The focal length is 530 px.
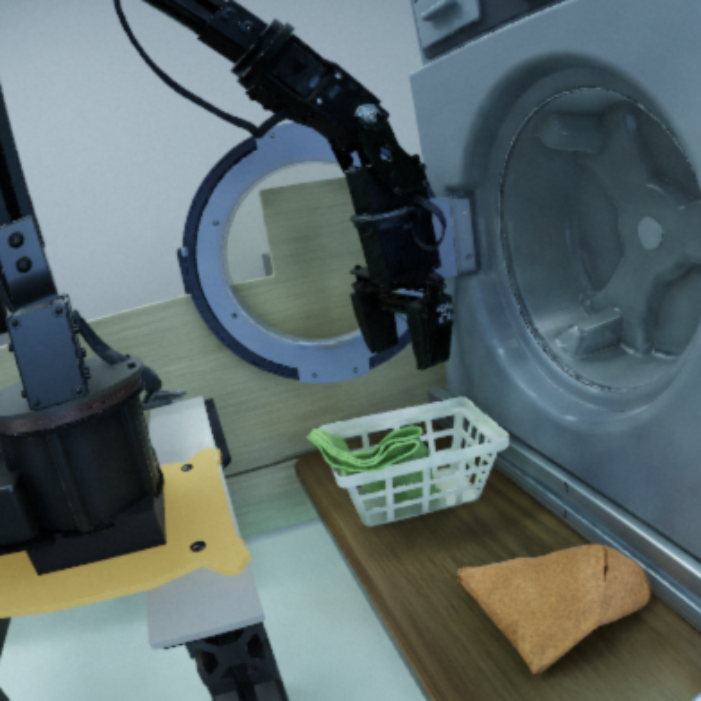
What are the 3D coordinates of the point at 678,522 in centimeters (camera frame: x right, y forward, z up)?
(21.1, 27.9, -10.2)

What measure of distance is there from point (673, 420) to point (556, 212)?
26.4cm

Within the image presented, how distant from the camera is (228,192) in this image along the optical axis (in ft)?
1.51

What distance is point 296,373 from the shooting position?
0.51 metres

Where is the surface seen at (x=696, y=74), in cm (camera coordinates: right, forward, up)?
(17.5, 20.5, 14.5)

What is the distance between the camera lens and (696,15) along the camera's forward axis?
190 mm

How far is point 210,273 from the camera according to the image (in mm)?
479

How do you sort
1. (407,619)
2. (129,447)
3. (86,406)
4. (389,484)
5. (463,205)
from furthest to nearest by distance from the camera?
1. (463,205)
2. (389,484)
3. (407,619)
4. (129,447)
5. (86,406)

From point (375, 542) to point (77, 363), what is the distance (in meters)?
0.27

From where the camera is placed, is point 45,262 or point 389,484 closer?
point 45,262

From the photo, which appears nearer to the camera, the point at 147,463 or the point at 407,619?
the point at 147,463

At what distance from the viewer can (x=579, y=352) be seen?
0.43 meters

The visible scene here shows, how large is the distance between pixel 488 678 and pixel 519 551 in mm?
123

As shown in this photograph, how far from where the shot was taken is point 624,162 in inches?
15.18

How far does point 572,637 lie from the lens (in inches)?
9.96

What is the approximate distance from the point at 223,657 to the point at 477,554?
215 mm

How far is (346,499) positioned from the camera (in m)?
0.47
